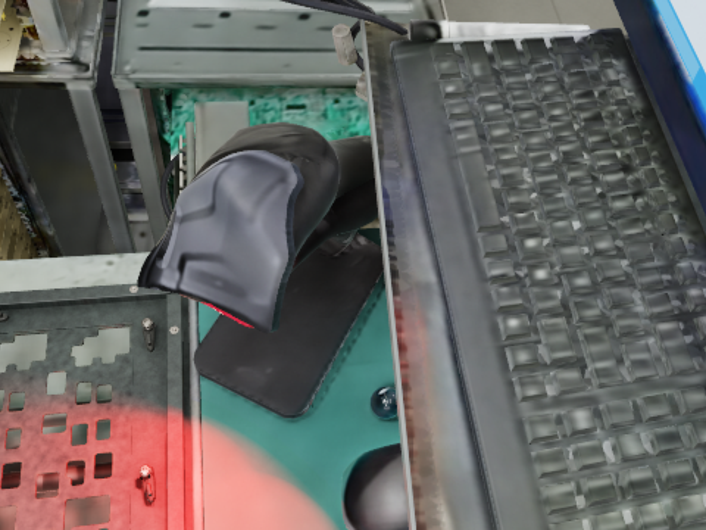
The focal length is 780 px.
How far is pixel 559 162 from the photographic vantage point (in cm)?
41.6

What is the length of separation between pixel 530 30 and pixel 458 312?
0.205 m

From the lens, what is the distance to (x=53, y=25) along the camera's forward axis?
2.171 ft

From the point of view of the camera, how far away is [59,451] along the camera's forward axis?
1.593 ft

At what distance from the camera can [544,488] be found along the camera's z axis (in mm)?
320

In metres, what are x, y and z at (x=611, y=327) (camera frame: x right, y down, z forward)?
(0.122, 0.030, 0.364)

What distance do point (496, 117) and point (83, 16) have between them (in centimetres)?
48.0

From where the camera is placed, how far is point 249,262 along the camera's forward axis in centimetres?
36.8

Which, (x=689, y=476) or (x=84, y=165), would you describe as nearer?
(x=689, y=476)

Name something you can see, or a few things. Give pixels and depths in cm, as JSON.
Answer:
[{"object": "black cables", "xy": [394, 27], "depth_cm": 46.8}, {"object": "scanner", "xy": [319, 274], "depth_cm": 54.7}, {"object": "dark grey carrier tray", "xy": [137, 398], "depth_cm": 50.6}, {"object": "grey keyboard tray", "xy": [436, 443], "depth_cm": 33.8}, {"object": "dark grey keyboard", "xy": [547, 336], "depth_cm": 35.6}]

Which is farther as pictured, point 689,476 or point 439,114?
point 439,114

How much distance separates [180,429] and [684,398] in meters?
0.298

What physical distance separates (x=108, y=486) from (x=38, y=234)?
0.522m

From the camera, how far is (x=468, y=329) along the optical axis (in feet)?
1.186

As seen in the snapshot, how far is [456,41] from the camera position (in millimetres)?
463

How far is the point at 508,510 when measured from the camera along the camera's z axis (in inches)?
12.52

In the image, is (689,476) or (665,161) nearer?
(689,476)

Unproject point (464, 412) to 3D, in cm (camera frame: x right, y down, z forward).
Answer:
(5.0, 6.6, 34.8)
